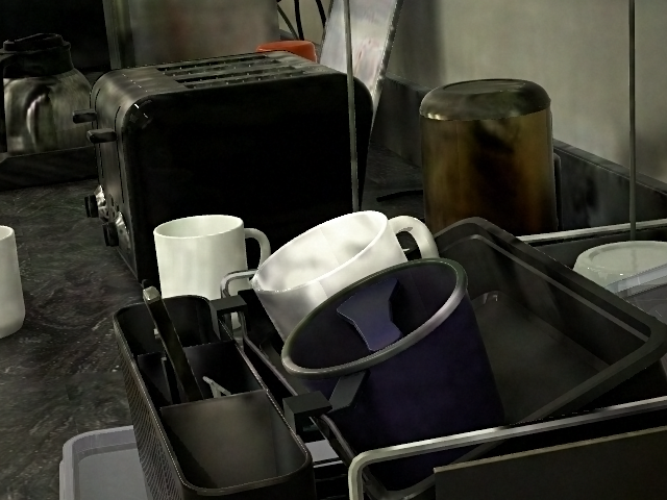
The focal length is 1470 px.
### Compute the depth of the dark canister lid @ (456,106) in camera coordinates. Answer in cm.
108.3 cm.

### Hey, which is nearer the camera, the surface at (386,468) or the surface at (8,65)?
The surface at (386,468).

### Of the two, the surface at (324,92) and the surface at (647,427), which is closest to the camera?
The surface at (647,427).

### hey which is further back, the surface at (379,345) or the surface at (385,453)
The surface at (379,345).

### Depth reading at the surface at (235,450), in cm?
67.5 cm.

### Calculate the distance from the dark canister lid @ (456,106) to the surface at (386,468). Answer in cm.
46.1 cm.

